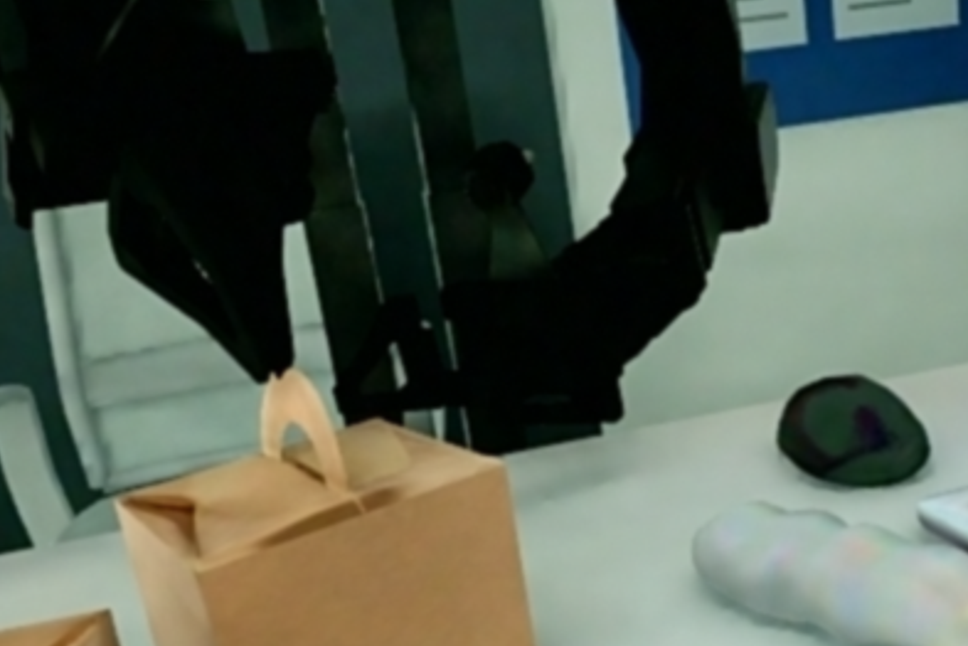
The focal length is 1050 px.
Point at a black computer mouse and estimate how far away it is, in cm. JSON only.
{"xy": [860, 432], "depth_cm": 49.5}
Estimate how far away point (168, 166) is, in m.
0.32
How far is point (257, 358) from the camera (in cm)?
33.0
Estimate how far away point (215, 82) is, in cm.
34.9
